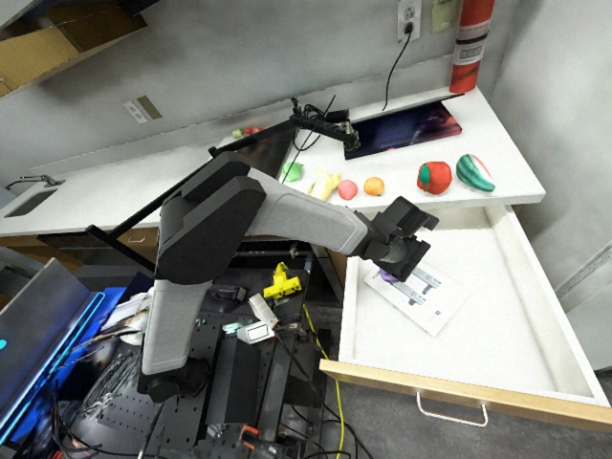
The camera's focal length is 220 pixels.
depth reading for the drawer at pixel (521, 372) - 17.0 in
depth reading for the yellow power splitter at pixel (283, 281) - 25.7 in
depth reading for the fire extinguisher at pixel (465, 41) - 27.5 in
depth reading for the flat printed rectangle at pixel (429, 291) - 22.4 in
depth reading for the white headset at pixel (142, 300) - 25.8 in
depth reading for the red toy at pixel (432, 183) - 20.7 in
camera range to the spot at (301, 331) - 21.7 in
